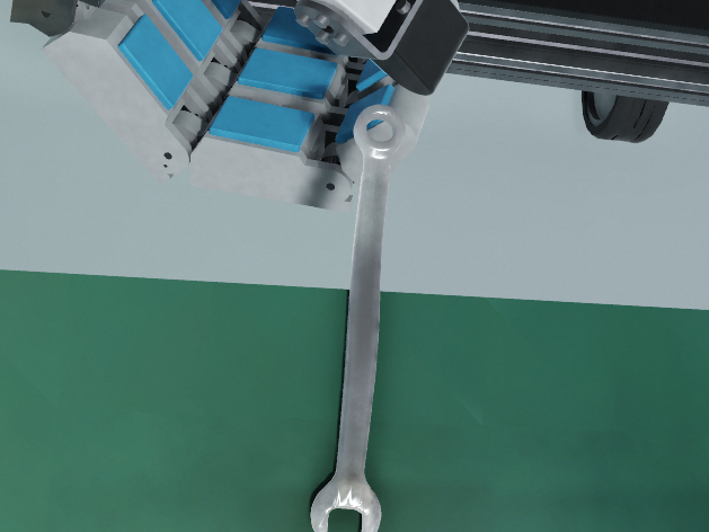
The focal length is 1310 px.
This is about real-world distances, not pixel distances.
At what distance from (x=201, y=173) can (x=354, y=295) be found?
9.8 centimetres

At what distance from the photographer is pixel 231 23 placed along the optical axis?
1.613ft

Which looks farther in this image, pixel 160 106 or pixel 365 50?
pixel 160 106

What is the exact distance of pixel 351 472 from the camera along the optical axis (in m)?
0.36

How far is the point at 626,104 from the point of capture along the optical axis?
3.592ft

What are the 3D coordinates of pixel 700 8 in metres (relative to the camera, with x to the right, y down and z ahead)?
(0.228, -0.170, 0.848)

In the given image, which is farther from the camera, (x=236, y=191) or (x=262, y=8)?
(x=262, y=8)

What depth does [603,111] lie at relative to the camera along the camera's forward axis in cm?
115.4

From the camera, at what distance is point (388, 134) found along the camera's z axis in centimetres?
42.1

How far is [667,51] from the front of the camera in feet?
3.09

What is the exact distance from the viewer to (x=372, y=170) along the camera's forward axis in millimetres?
384

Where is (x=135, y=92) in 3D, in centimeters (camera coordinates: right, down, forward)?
(-7.2, -5.7, 43.2)

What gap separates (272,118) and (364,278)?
0.302 feet

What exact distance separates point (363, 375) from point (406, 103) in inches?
3.99

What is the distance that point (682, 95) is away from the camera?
963mm

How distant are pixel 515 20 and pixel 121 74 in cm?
47.9

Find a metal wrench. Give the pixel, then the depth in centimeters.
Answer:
(362, 320), 37.4 centimeters

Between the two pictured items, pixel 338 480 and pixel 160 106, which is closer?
pixel 338 480
